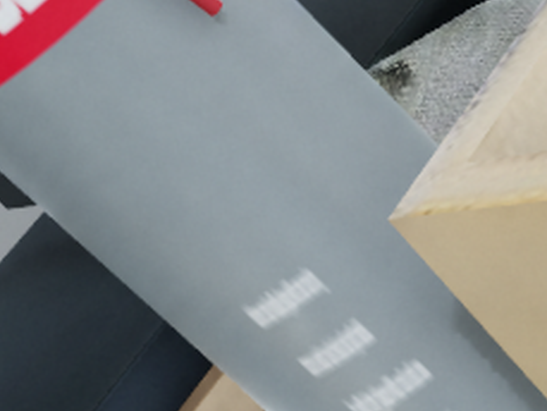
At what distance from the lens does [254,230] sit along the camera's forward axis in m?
0.23

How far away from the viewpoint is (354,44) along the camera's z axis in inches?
16.24

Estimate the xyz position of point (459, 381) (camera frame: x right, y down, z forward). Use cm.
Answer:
(2.9, 2.7, 24.7)

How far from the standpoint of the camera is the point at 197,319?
0.811 ft

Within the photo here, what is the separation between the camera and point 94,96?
22.7cm

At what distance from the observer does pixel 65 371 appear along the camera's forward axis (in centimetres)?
37.9

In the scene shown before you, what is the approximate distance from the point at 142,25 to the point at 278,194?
3.2cm

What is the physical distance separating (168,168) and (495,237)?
0.06 m

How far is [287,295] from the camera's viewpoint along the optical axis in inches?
9.44

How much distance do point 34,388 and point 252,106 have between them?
172 mm

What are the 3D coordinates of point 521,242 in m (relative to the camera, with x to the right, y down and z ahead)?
(0.030, 0.004, 0.190)

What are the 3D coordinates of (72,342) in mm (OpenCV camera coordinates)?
(-49, 34, 390)

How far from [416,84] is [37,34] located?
145 millimetres

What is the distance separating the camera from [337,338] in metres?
0.24

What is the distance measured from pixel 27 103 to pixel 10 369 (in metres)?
0.19

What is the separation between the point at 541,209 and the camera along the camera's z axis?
18.1 centimetres

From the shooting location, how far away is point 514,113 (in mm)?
206
